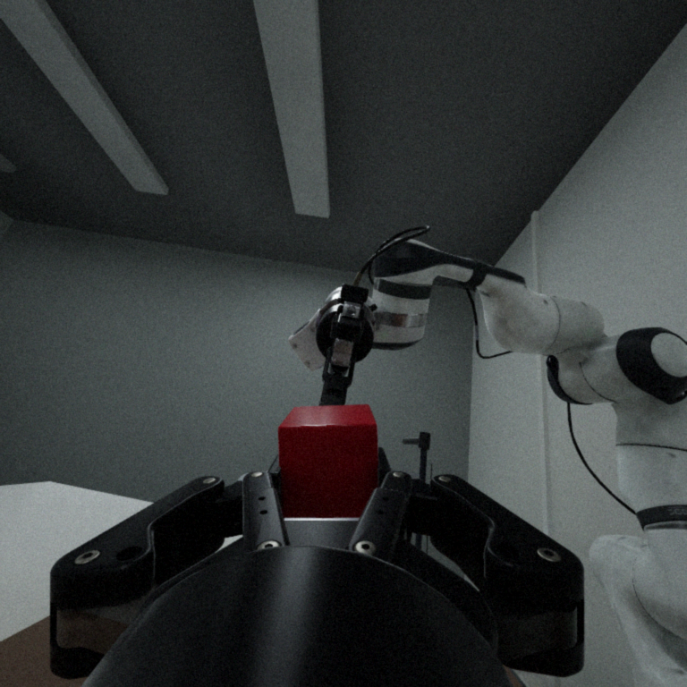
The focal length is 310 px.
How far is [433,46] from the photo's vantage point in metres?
1.340

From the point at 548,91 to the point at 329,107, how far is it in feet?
3.436

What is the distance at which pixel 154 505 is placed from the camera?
0.355ft

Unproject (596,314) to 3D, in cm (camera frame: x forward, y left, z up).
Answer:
(52.9, -43.3, 5.0)

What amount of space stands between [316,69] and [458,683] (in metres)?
1.936

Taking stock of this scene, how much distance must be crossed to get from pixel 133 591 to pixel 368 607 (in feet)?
0.248

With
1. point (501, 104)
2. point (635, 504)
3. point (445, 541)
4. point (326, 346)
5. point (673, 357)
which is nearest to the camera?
point (445, 541)

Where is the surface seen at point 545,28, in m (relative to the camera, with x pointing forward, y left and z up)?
(1.224, -0.800, 1.250)

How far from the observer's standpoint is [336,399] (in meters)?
0.330

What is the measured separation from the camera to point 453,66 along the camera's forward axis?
1.391m

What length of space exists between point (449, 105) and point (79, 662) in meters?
2.022

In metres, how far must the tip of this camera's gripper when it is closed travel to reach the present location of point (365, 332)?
0.228

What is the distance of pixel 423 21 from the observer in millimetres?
1271

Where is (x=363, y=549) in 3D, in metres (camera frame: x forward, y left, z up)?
(0.079, -0.005, -0.053)

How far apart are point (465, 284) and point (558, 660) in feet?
1.631

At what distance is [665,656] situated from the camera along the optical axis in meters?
0.429

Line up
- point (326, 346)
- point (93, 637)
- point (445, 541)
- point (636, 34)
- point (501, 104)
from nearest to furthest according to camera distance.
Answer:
point (93, 637), point (445, 541), point (326, 346), point (636, 34), point (501, 104)

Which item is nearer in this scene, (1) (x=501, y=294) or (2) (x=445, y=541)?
(2) (x=445, y=541)

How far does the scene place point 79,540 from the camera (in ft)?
2.619

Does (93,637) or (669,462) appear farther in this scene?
(669,462)

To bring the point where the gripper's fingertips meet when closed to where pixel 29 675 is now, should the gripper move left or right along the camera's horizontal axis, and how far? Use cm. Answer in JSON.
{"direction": "left", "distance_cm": 38.2}

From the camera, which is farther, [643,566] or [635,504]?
[635,504]

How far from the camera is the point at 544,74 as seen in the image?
1360mm

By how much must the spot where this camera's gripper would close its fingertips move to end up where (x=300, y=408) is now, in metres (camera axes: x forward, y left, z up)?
(0.009, 0.020, 0.031)

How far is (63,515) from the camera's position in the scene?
3.136 ft

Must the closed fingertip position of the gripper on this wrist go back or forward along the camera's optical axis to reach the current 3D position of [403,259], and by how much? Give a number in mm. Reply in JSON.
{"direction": "forward", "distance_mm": 280}

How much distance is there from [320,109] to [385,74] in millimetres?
356
